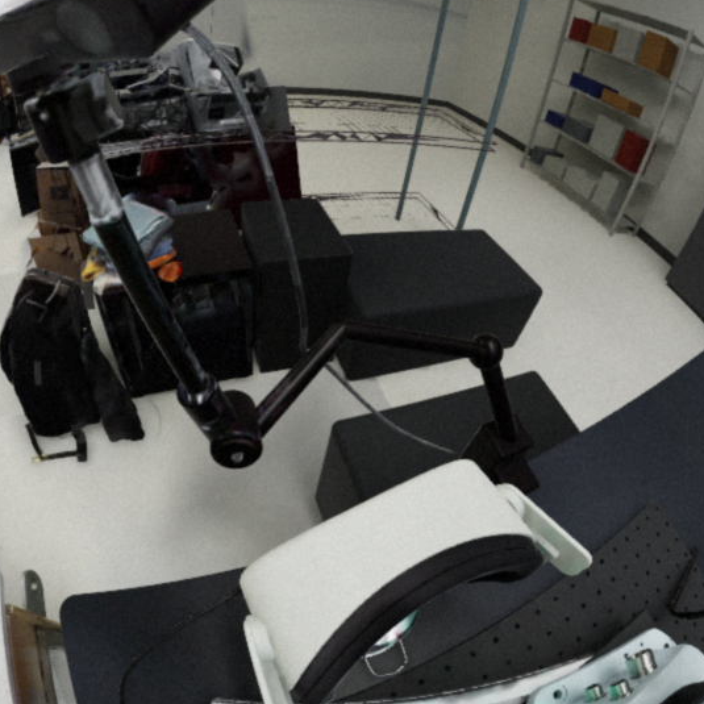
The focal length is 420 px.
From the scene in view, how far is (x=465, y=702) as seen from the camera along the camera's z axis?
224 mm

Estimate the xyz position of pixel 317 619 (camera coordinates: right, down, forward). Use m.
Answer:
(-0.015, 0.133, 0.178)

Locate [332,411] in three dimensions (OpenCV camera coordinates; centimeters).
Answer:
(-6.2, 18.8, 131.5)

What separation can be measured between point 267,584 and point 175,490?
0.981m

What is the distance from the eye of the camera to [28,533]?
822mm

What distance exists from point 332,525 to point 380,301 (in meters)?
1.045

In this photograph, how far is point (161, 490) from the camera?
40.27 inches

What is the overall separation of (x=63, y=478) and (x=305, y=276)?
0.921 metres

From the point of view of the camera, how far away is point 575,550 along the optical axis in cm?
22.4

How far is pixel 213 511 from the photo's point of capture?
1018 millimetres

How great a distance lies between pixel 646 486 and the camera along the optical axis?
436 mm

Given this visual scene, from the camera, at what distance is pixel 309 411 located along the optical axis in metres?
1.300

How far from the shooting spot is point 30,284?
88.4cm

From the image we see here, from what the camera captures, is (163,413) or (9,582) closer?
(9,582)

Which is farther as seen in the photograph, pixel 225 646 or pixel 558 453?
pixel 558 453

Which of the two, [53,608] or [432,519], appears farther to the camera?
[53,608]

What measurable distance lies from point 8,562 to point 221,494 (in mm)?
661
